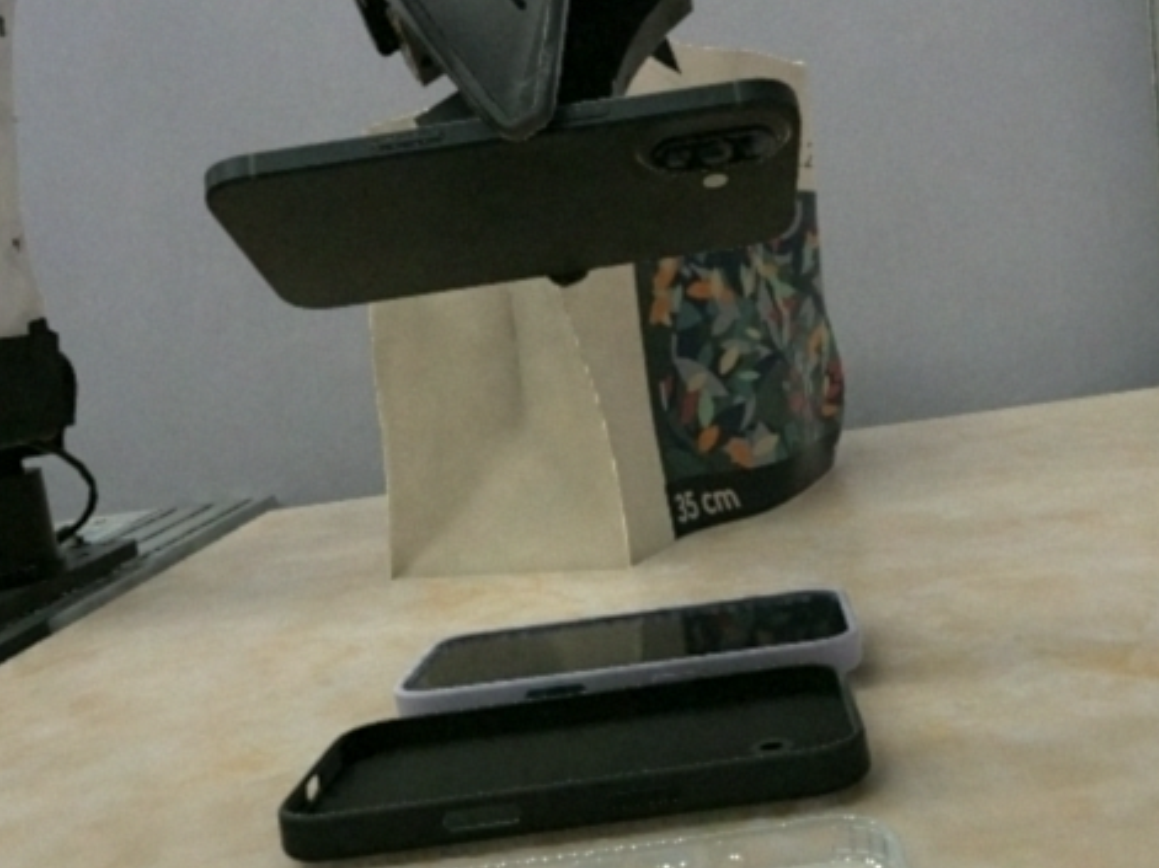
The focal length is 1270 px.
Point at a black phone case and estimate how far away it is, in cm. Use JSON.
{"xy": [805, 741], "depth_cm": 34.1}
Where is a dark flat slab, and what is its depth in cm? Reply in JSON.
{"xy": [591, 205], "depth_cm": 33.1}
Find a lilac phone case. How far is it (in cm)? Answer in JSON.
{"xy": [835, 652], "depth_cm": 39.1}
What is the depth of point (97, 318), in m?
0.978
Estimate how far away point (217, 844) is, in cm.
33.9
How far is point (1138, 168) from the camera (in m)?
0.967
